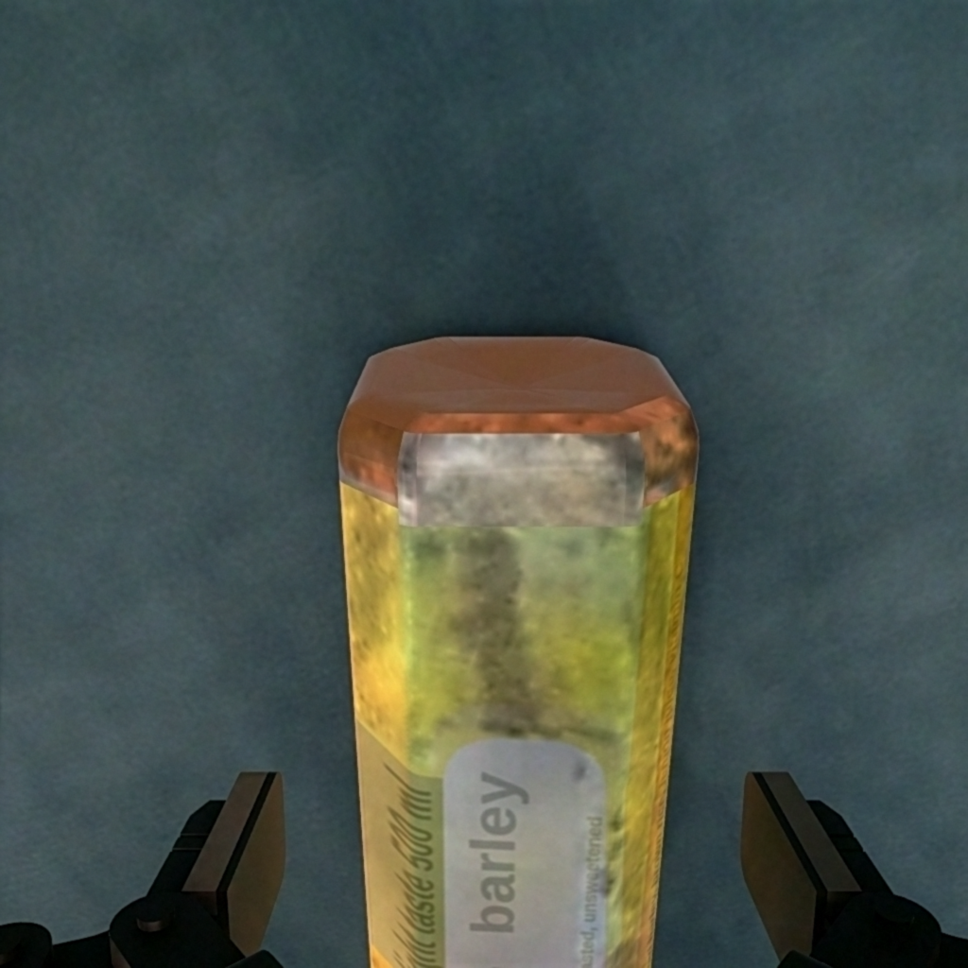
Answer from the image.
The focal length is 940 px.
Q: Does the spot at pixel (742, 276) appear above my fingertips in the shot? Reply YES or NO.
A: YES
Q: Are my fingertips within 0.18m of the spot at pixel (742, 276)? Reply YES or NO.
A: YES
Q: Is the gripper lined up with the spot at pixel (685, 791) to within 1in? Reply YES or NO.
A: NO
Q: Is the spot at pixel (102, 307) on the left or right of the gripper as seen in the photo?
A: Left
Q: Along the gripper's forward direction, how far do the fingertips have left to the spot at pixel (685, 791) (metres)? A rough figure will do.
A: 0.06m
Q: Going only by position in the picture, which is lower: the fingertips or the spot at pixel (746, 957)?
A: The spot at pixel (746, 957)
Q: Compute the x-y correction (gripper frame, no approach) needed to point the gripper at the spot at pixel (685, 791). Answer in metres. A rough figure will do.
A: Right: 0.05m, down: 0.03m
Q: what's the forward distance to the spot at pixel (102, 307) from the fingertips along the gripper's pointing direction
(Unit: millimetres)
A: 38mm
